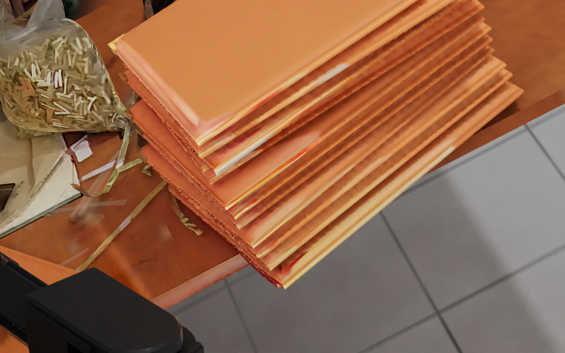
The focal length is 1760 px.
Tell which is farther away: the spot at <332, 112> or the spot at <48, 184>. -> The spot at <48, 184>
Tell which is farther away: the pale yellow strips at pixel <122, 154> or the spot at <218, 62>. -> The pale yellow strips at pixel <122, 154>
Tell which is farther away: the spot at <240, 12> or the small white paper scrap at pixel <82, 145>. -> The small white paper scrap at pixel <82, 145>
